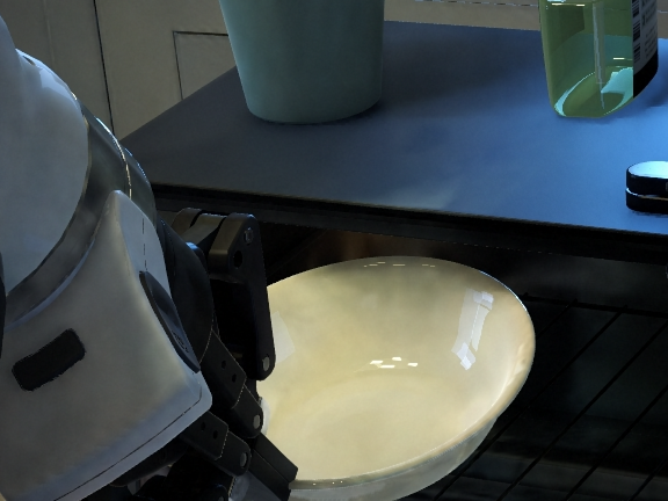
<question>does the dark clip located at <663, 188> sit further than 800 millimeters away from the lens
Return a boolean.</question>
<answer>True</answer>
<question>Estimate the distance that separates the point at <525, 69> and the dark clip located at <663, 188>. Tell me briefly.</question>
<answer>approx 183 millimeters</answer>
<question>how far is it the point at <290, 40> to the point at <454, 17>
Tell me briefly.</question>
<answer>About 1434 millimeters.</answer>
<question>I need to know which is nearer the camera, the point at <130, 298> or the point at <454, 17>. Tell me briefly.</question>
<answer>The point at <130, 298>, I think.</answer>
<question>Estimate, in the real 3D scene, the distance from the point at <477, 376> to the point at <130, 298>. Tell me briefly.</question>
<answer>Close to 296 millimeters.</answer>
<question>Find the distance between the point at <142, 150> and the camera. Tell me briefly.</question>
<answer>I'd say 1144 millimeters.</answer>
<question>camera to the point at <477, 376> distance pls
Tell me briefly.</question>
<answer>1069 millimeters or so.</answer>
